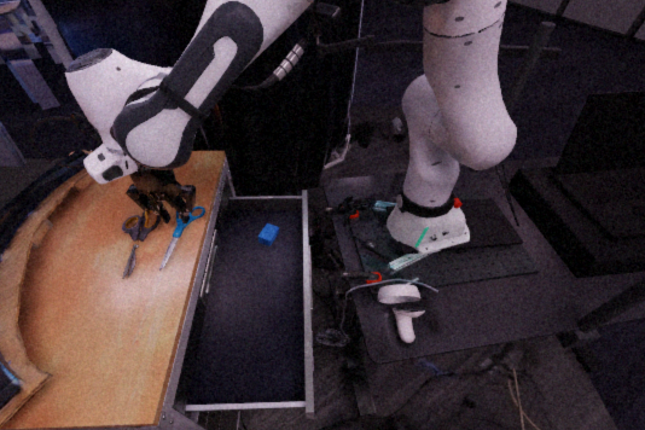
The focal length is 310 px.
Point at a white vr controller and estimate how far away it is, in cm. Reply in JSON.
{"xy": [391, 292], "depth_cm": 68.2}
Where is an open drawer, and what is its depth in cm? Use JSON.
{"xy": [185, 383], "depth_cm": 61.2}
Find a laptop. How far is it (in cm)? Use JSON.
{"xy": [627, 179], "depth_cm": 92.4}
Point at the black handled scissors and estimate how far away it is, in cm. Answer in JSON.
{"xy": [134, 234], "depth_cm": 71.3}
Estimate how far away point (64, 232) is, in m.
0.727
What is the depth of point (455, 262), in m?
0.821
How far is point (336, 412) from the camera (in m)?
1.259
